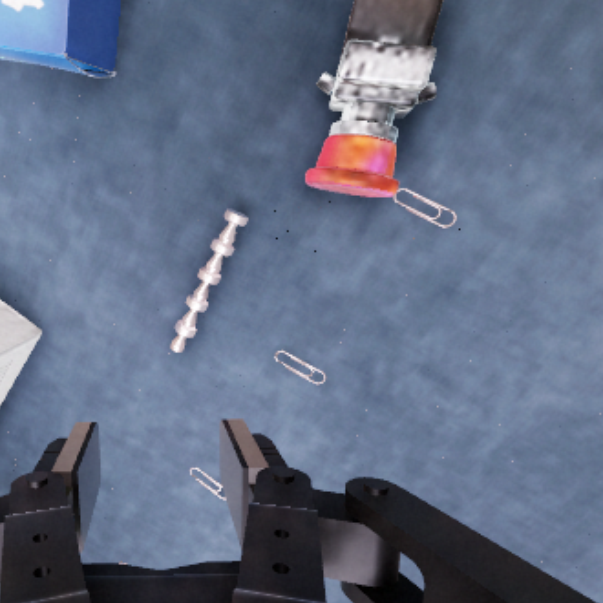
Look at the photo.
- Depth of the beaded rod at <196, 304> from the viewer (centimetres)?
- roughly 24.2 centimeters
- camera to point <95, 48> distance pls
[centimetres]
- roughly 20.1 centimeters
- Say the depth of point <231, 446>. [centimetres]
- roughly 13.1 centimeters
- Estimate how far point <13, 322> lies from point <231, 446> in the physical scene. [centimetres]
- roughly 18.3 centimeters
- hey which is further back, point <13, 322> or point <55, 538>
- point <13, 322>
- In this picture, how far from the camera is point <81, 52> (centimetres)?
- roughly 18.9 centimeters
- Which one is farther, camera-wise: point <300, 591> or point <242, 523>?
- point <242, 523>
